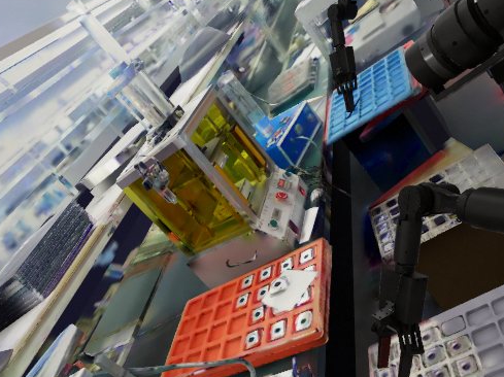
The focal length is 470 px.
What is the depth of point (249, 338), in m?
1.162
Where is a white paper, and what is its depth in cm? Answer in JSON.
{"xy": [283, 302], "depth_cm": 117.5}
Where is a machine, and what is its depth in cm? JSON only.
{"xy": [229, 221], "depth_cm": 141.8}
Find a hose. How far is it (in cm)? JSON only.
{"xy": [150, 371], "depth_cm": 87.7}
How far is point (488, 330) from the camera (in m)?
1.049
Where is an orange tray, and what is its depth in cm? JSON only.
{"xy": [212, 330], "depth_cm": 132.0}
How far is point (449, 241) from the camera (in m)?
1.714
